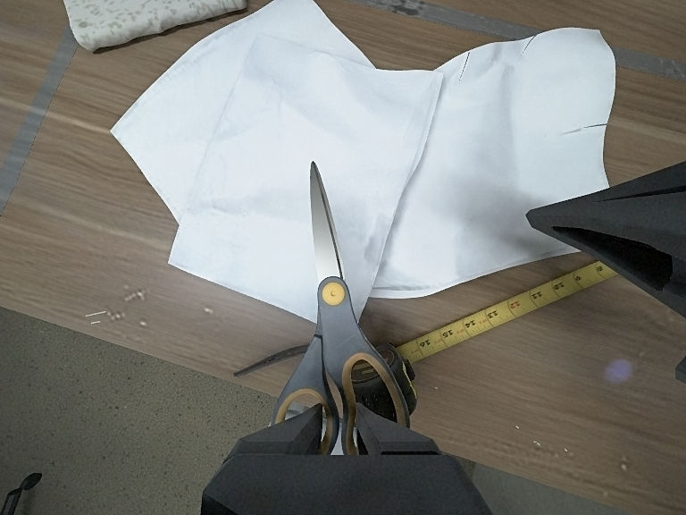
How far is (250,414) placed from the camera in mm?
1024

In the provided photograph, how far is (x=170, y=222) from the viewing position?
22.9 cm

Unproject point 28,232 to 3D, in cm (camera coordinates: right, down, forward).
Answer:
(-34.8, -2.8, 22.9)

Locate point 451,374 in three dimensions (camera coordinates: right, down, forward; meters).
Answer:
(0.111, 0.120, 0.213)

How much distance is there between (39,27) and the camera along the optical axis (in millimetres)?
250

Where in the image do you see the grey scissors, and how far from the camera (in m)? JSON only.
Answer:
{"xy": [344, 339], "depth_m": 0.125}

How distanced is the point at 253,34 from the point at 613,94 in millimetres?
375

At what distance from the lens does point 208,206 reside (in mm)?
226

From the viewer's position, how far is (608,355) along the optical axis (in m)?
0.213

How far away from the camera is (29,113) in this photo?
24.0 cm

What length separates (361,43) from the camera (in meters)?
0.244

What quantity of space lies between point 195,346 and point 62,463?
1.716m

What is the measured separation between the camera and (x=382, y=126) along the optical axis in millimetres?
216

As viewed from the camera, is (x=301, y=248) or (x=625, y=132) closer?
(x=301, y=248)

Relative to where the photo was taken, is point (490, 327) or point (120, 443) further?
point (120, 443)

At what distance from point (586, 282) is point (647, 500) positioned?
21.6cm

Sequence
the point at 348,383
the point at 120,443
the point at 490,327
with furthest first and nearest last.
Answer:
the point at 120,443
the point at 490,327
the point at 348,383

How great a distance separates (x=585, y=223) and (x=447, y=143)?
15.3 cm
